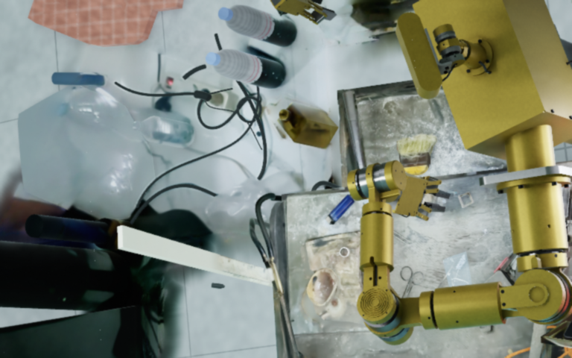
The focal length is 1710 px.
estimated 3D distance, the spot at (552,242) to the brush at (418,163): 0.80 meters
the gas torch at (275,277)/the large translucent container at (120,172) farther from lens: the large translucent container
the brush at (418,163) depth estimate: 3.91 meters
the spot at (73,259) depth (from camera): 4.81 meters
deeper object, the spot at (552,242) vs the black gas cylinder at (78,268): the black gas cylinder at (78,268)
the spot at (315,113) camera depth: 4.67 meters
